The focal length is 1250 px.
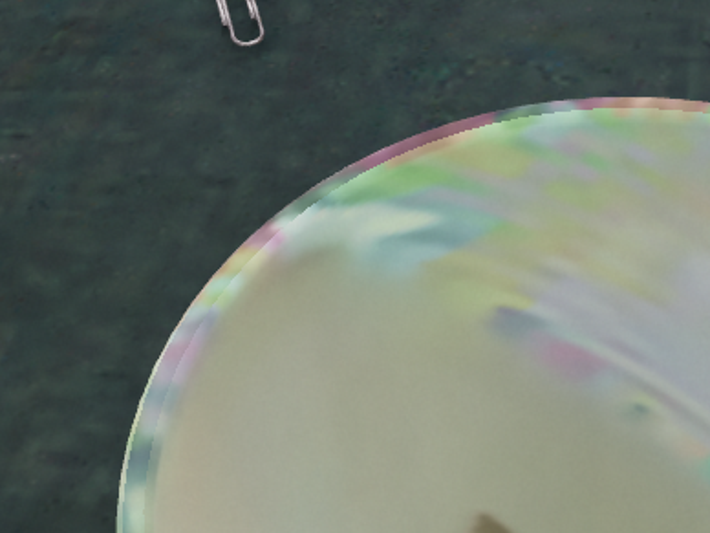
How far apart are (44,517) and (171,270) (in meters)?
0.051

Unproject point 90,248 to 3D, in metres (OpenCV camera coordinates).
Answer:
(-0.048, -0.003, 0.232)

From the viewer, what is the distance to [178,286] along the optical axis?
0.224m

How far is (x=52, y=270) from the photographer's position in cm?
22.9

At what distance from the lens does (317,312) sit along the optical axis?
0.376 feet

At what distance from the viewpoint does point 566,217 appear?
12.2cm

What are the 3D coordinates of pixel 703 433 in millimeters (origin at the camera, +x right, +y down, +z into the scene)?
(39, 19, 138)

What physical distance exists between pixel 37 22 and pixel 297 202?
0.186 m

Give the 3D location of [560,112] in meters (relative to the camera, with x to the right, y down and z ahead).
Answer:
(0.019, -0.014, 0.114)

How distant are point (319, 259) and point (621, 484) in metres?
0.058

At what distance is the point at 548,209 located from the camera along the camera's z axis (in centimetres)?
12.1

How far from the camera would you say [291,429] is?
4.62 inches

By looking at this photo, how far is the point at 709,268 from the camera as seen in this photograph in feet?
0.403

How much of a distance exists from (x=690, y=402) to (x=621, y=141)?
36 millimetres

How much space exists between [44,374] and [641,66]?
0.129m

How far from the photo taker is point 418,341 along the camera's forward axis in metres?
0.127

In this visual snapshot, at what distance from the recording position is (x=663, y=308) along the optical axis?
5.05 inches

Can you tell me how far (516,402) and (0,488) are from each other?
97mm
